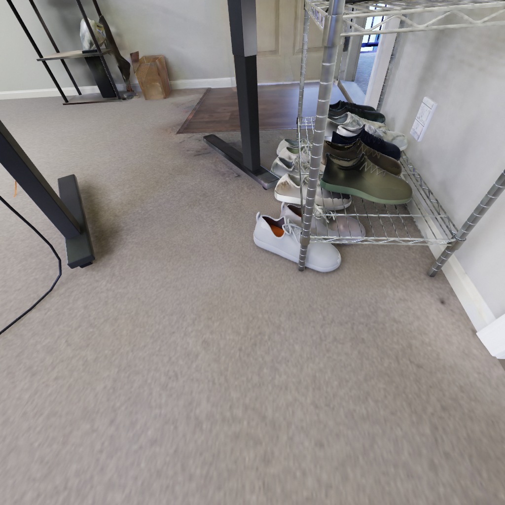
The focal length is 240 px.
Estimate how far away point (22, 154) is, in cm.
68.4
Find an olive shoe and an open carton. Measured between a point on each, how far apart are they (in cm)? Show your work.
Olive shoe: at (337, 175), depth: about 74.4 cm
Open carton: at (152, 90), depth: about 216.9 cm
Difference in the image plane: about 171.0 cm
Depth difference = 216.9 - 74.4 = 142.5 cm
Straight-line distance = sqrt(difference in the image plane^2 + depth difference^2) = sqrt(171.0^2 + 142.5^2) = 222.6 cm
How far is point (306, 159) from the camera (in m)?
1.16
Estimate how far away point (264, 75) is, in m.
2.10
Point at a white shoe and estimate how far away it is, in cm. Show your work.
Position in the image: (272, 229)
Opposite edges: (274, 253), (281, 217)
Span in the image = sqrt((281 - 274)^2 + (253 - 217)^2) = 37 px
Physical span: about 12.5 cm
Distance = focal length * physical span / span in the image = 240 * 12.5 / 37 = 81.1 cm
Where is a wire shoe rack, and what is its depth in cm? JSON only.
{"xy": [330, 33], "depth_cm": 34.7}
